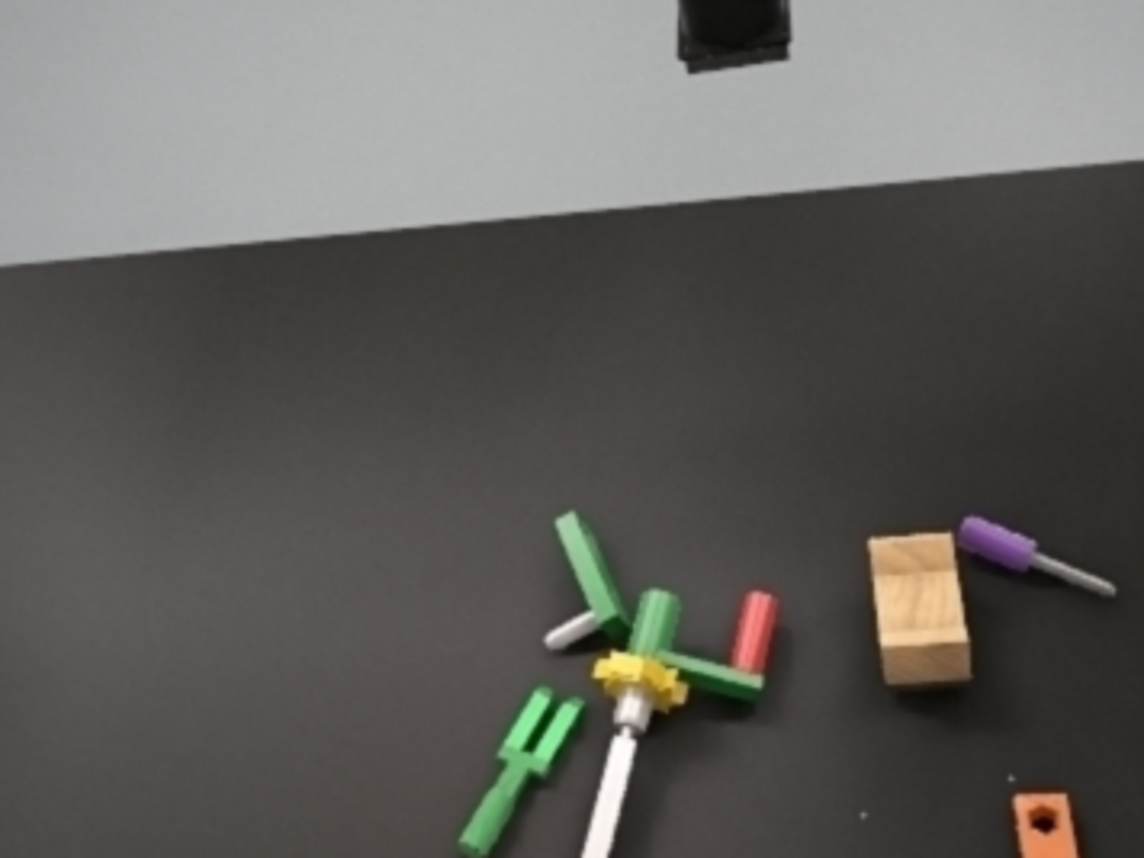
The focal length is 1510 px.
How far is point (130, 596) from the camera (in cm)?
80.3
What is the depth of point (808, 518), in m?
0.735
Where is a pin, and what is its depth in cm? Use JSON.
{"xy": [981, 538], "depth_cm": 68.6}
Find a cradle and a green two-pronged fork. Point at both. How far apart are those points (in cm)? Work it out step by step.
Cradle: at (936, 660), depth ≈ 64.0 cm
Green two-pronged fork: at (518, 772), depth ≈ 66.6 cm
Difference across the image ≈ 18.6 cm
Depth difference = 66.6 - 64.0 = 2.6 cm
Distance = √(difference across the image² + depth difference²) = √(18.6² + 2.6²) = 18.8 cm
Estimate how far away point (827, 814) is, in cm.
62.8
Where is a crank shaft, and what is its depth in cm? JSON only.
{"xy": [621, 676], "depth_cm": 65.8}
